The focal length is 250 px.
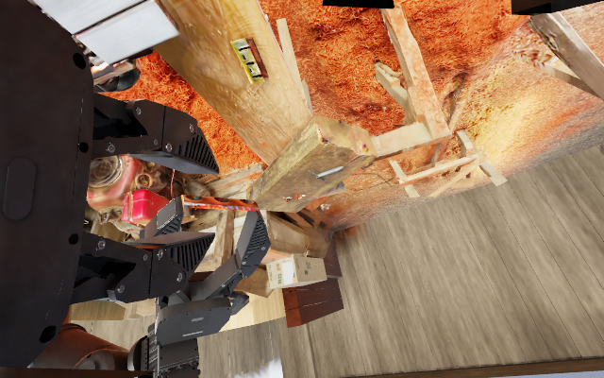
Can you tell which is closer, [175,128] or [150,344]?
[175,128]

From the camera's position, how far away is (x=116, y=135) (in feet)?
0.362

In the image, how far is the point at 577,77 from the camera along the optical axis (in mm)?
1074

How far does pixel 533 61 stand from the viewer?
1.311 metres

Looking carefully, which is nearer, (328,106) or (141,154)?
(141,154)

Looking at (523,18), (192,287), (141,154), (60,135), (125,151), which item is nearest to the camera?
(60,135)

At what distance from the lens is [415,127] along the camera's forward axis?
89.3cm

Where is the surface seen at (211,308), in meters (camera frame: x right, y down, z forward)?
(-0.103, 0.136, 0.287)

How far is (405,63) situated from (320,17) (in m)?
0.407

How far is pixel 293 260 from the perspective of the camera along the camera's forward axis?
1.906 metres

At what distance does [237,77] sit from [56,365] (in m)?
0.519

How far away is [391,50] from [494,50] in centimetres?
49.0

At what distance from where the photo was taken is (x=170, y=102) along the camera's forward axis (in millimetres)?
1281

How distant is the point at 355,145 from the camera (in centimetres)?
58.0

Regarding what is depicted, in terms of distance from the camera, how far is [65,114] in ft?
0.205

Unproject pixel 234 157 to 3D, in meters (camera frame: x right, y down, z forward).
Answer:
(-0.498, -0.233, 1.858)

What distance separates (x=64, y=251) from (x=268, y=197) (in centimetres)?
67.3
